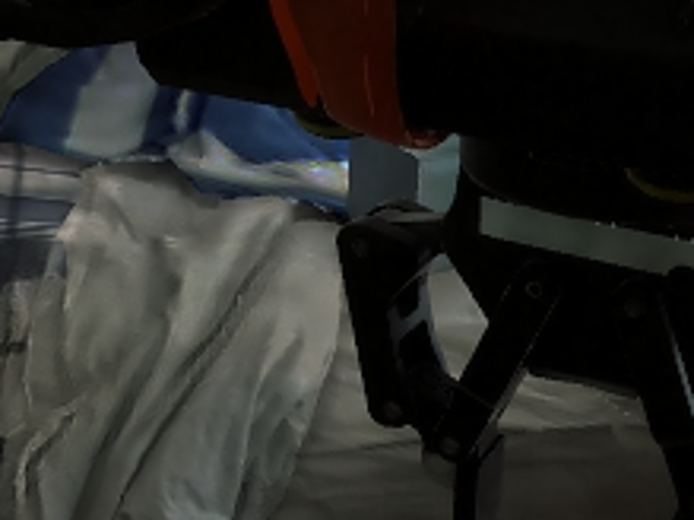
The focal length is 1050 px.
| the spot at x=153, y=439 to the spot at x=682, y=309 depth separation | 50.3 centimetres. |
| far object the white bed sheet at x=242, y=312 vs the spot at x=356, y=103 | The white bed sheet at x=242, y=312. |
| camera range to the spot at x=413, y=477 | 83.3 centimetres. |
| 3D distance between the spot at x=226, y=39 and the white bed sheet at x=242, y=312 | 65.1 centimetres. |
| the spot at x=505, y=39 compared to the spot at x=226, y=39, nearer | The spot at x=505, y=39. |
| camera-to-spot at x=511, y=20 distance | 15.0 centimetres. |
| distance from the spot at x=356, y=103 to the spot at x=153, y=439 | 61.3 centimetres. |
